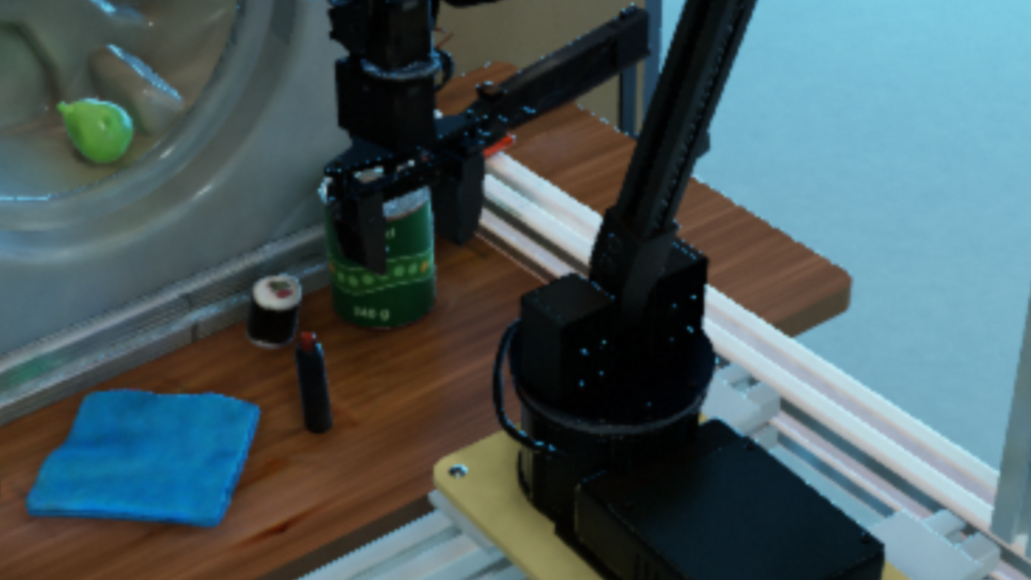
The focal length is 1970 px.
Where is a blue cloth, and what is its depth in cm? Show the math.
Position in the image: (207, 454)
Endpoints: (53, 451), (244, 462)
Size in pixels = √((244 - 53)² + (462 - 451)²) = 191 px
Actual size ≈ 11.0 cm
Depth = focal length × actual size / size in pixels = 1970 × 11.0 / 191 = 113.5 cm
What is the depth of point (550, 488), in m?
0.969
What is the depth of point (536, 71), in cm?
129.0
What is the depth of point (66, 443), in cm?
112.1
